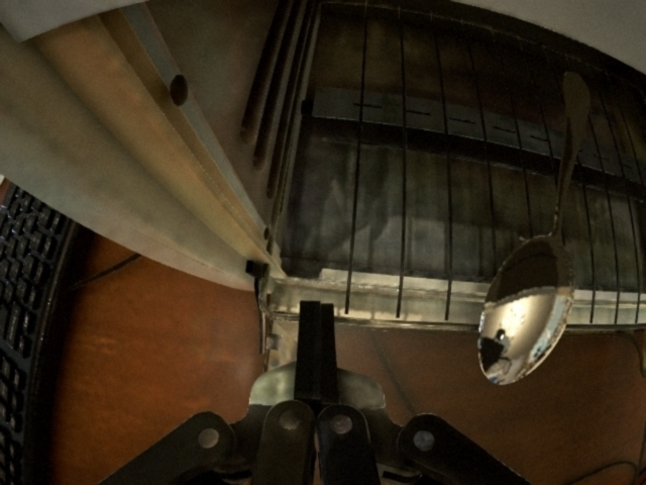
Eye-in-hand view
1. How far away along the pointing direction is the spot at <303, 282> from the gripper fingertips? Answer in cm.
Something like 4cm.
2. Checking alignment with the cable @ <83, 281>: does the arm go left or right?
I'd say left.
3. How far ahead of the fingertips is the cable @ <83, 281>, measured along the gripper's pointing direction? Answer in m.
0.06m in the pointing direction.
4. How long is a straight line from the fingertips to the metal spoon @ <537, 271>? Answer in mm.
It's 87mm.
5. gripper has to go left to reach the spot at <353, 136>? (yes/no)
No
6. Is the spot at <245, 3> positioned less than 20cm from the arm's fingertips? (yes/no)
Yes
